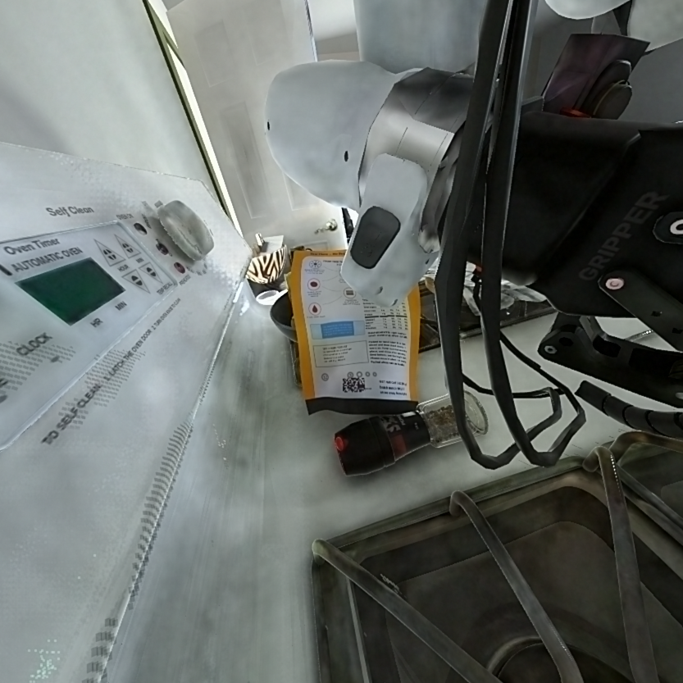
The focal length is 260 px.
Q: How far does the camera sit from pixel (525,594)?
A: 14.0 centimetres
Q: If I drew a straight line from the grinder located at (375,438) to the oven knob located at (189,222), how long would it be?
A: 24.1 centimetres
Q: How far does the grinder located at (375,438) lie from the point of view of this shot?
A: 21.5 centimetres
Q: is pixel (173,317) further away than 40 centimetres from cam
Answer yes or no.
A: no
